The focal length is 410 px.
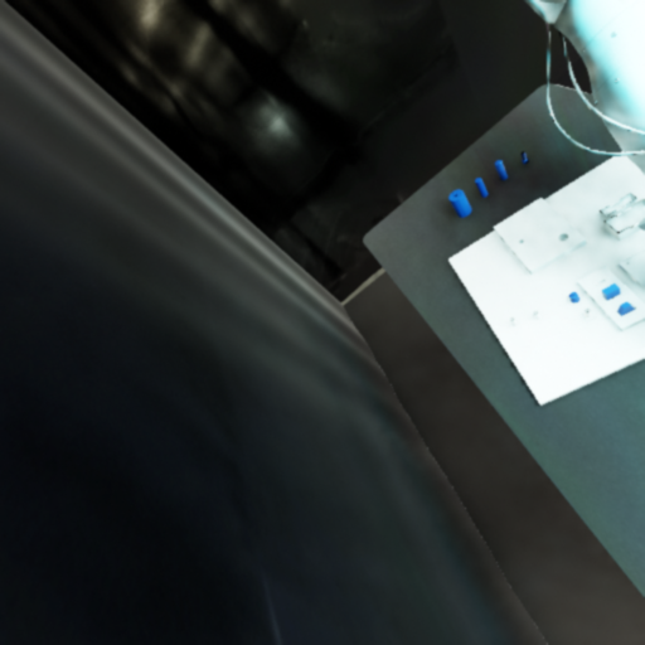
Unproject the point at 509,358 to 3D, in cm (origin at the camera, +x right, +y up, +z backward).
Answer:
(33.5, -6.4, -73.2)

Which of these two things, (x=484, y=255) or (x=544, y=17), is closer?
(x=544, y=17)

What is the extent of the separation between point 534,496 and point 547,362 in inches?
30.48

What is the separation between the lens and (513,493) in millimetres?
1280

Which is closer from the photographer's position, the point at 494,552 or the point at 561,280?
the point at 561,280

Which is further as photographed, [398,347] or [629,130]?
[398,347]

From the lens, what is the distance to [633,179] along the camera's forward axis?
755 millimetres

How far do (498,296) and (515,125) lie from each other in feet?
1.657

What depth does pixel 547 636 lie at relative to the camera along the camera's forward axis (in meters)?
1.073

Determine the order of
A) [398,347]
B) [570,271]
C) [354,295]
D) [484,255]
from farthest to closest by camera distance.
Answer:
[354,295] > [398,347] > [484,255] > [570,271]

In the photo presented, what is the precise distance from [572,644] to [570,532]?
26.1cm

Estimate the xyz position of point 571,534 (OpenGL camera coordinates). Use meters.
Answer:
(0.700, -0.597, -1.147)

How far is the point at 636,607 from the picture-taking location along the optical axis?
1005 mm

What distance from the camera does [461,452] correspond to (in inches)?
56.39

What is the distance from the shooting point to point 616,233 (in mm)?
706

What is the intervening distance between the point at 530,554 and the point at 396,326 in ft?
3.258

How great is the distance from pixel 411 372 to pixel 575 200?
1023 millimetres

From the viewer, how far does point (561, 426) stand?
0.632 m

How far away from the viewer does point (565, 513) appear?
1179mm

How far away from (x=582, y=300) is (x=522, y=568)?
894 millimetres

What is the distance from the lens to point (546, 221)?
803 mm

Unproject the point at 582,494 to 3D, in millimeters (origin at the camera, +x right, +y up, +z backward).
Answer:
(367, -242, -575)

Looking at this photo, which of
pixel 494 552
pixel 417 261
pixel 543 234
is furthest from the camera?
pixel 494 552
